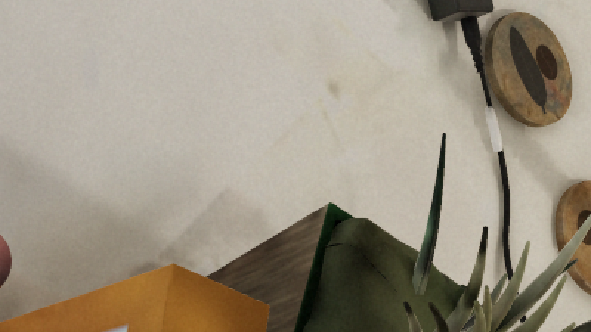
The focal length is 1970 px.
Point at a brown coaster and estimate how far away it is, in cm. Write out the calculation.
Position in the image: (529, 81)
Edge pixels: (502, 17), (554, 122)
Span in pixels = sqrt((554 - 502)^2 + (122 - 17)^2) = 117 px
True span ≈ 9.7 cm
Depth = focal length * true span / span in pixels = 1970 * 9.7 / 117 = 163.3 cm
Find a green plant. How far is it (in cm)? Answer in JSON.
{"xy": [319, 288], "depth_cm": 118.7}
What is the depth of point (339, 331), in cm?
115.6
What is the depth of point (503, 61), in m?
1.60
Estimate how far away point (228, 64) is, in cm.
139.0
